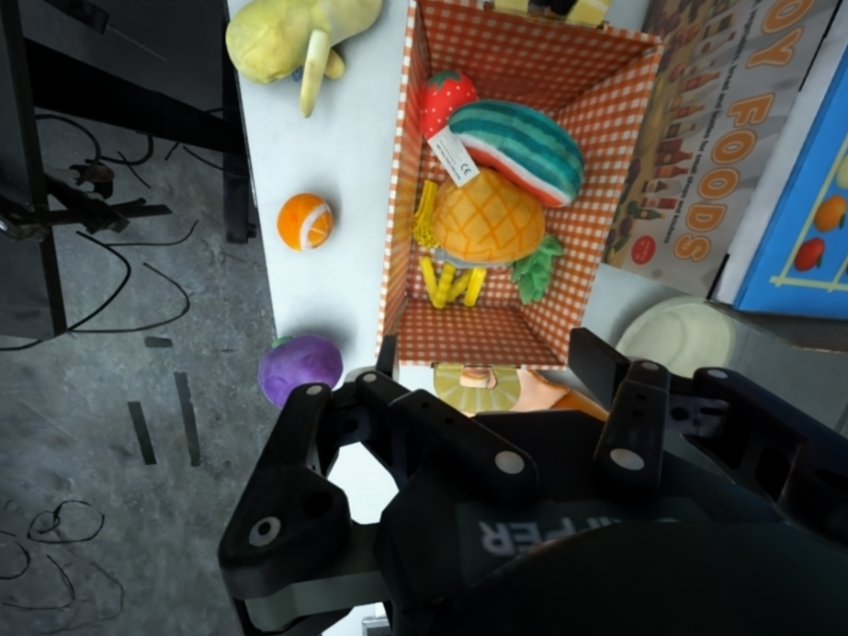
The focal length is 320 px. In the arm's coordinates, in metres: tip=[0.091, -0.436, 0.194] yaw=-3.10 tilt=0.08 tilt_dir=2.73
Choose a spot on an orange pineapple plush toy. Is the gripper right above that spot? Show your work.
Orange pineapple plush toy: pixel (496, 229)
Going straight down, the gripper lands at: (432, 261)
Gap right in the picture ≈ 0.040 m
Gap up in the picture ≈ 0.045 m
Picture right, in the arm's axes = (cos(yaw), sin(yaw)) = (cos(-3.10), sin(-3.10)) = (-0.999, -0.042)
Picture up, in the arm's axes = (-sin(yaw), cos(yaw)) = (0.042, -0.999)
Move = gap right · picture right + gap up · picture up = 0.040 · (-0.999, -0.042) + 0.045 · (0.042, -0.999) = (-0.038, -0.047) m
New position = tip + move = (0.091, -0.436) + (-0.038, -0.047) = (0.053, -0.483) m
Distance to move = √((-0.038)² + (-0.047)²) = 0.060 m
Lined up (within 0.02 m)? 0.060 ≥ 0.02, so no
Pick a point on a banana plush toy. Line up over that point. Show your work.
Banana plush toy: pixel (265, 27)
Going straight down, the gripper lands at: (432, 261)
Gap right in the picture ≈ -0.126 m
Gap up in the picture ≈ 0.195 m
Picture right, in the arm's axes = (cos(yaw), sin(yaw)) = (cos(-3.10), sin(-3.10)) = (-0.999, -0.042)
Picture up, in the arm's axes = (-sin(yaw), cos(yaw)) = (0.042, -0.999)
Move = gap right · picture right + gap up · picture up = -0.126 · (-0.999, -0.042) + 0.195 · (0.042, -0.999) = (0.134, -0.190) m
New position = tip + move = (0.091, -0.436) + (0.134, -0.190) = (0.225, -0.626) m
Distance to move = √(0.134² + (-0.190)²) = 0.232 m
Already lined up (within 0.02 m)? 0.232 ≥ 0.02, so no
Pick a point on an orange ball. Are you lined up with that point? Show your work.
Orange ball: pixel (314, 215)
Going straight down, the gripper lands at: (432, 261)
Gap right in the picture ≈ -0.112 m
Gap up in the picture ≈ 0.059 m
Picture right, in the arm's axes = (cos(yaw), sin(yaw)) = (cos(-3.10), sin(-3.10)) = (-0.999, -0.042)
Picture up, in the arm's axes = (-sin(yaw), cos(yaw)) = (0.042, -0.999)
Move = gap right · picture right + gap up · picture up = -0.112 · (-0.999, -0.042) + 0.059 · (0.042, -0.999) = (0.114, -0.054) m
New position = tip + move = (0.091, -0.436) + (0.114, -0.054) = (0.205, -0.490) m
Distance to move = √(0.114² + (-0.054)²) = 0.126 m
Lined up (within 0.02 m)? 0.126 ≥ 0.02, so no
